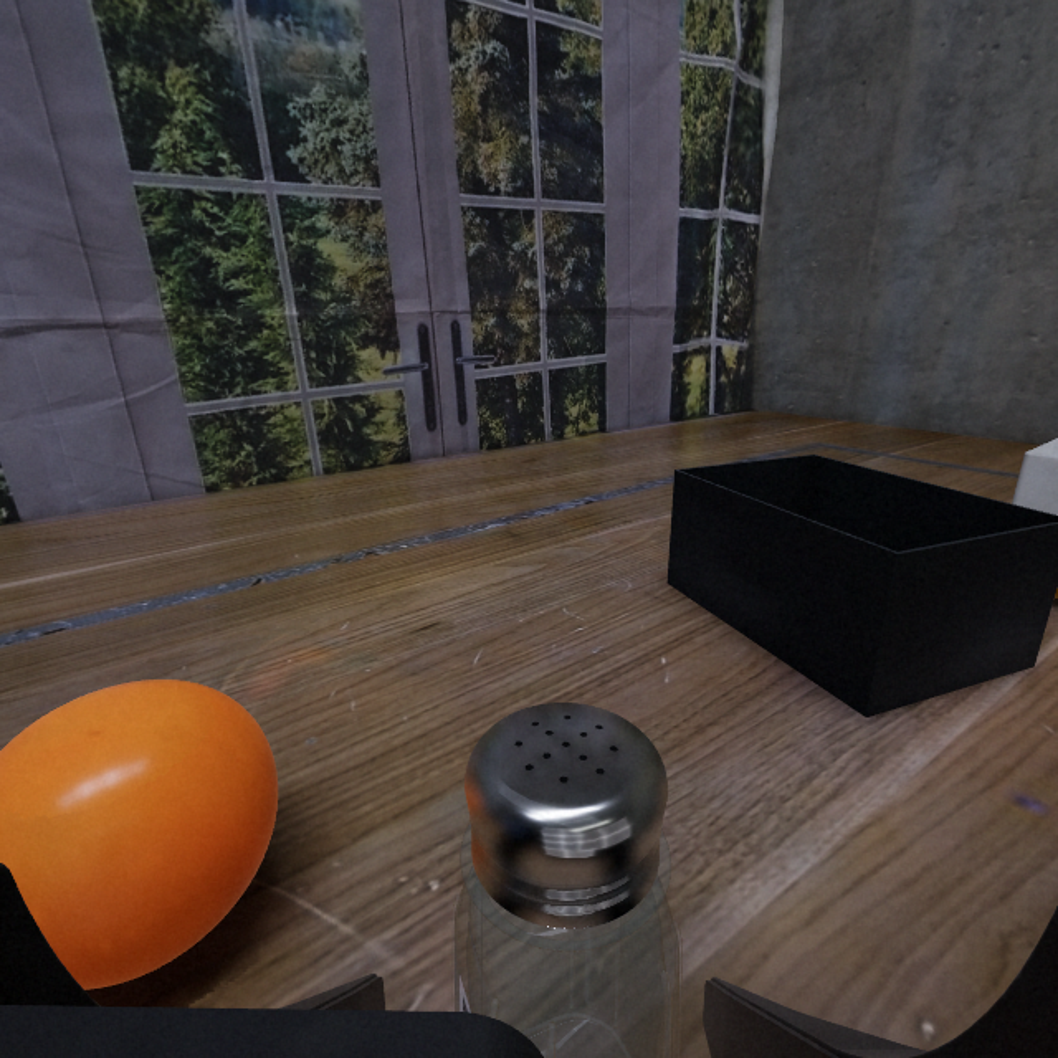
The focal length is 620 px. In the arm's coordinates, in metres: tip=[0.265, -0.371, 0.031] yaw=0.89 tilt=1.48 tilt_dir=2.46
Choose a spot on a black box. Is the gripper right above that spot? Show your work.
Black box: at (771, 548)
Going straight down, the gripper lands: below the image
Offset right in the image ≈ 0.116 m
Offset up in the image ≈ 0.208 m
Image right, in the arm's axes = (cos(yaw), sin(yaw)) = (cos(0.89), sin(0.89)) = (0.629, 0.777)
Image up, in the arm's axes = (-sin(yaw), cos(yaw)) = (-0.777, 0.629)
Move = offset right · image right + offset up · image up = 0.116 · (0.629, 0.777) + 0.208 · (-0.777, 0.629) = (-0.089, 0.221) m
Target = tip + move = (0.265, -0.371) + (-0.089, 0.221) = (0.176, -0.150) m
Distance to move = √((-0.089)² + 0.221²) = 0.238 m
Lined up (within 0.02 m)? 0.238 ≥ 0.02, so no
